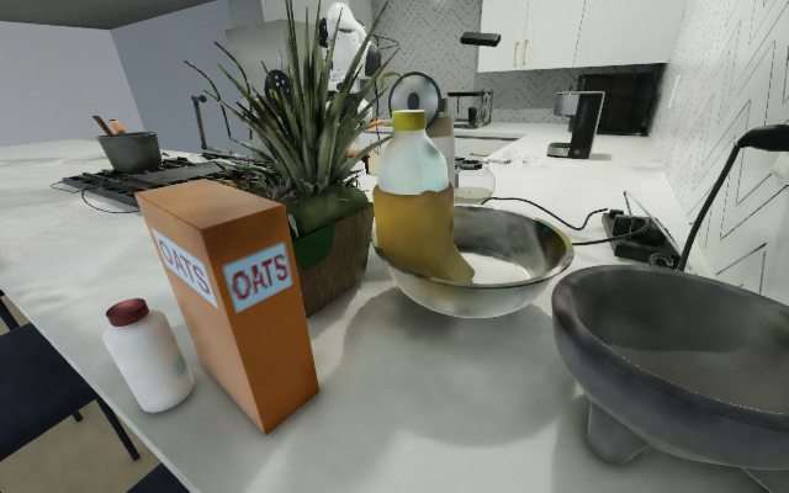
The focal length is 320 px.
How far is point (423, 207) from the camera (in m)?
0.363
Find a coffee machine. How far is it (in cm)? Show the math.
Location: (584, 128)
Edge pixels: (569, 158), (581, 91)
Span in pixels = √((581 - 569)² + (158 - 91)²) = 68 px
Physical span ≈ 26.2 cm
Depth = focal length · physical span / span in pixels = 320 · 26.2 / 68 = 123.3 cm
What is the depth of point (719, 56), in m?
0.818
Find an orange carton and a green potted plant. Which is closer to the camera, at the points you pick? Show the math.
Orange carton: pixel (252, 358), depth ≈ 27.0 cm
Green potted plant: pixel (310, 153), depth ≈ 42.1 cm
Depths: 27.0 < 42.1
Closer: orange carton
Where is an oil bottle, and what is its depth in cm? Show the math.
Location: (418, 238)
Edge pixels: (373, 211), (453, 191)
Span in pixels = √((453 - 373)² + (211 - 191)²) = 82 px
Physical span ≈ 10.0 cm
Depth = focal length · physical span / span in pixels = 320 · 10.0 / 82 = 39.0 cm
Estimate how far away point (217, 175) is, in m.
1.189
